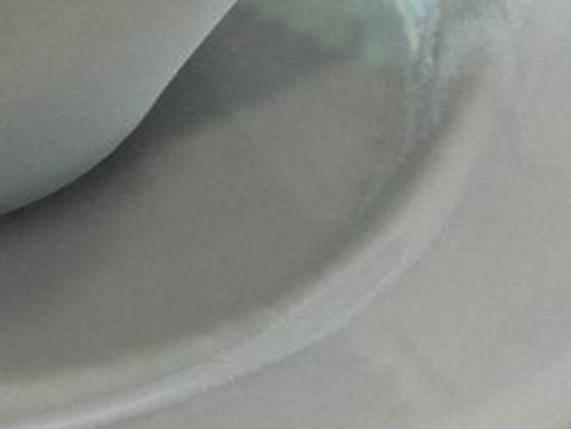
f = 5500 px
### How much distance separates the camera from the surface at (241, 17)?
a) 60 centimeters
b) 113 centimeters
a)

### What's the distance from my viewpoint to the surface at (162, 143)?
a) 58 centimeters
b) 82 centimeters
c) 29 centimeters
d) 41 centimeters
a)

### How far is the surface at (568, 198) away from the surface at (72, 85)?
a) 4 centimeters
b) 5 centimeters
b)

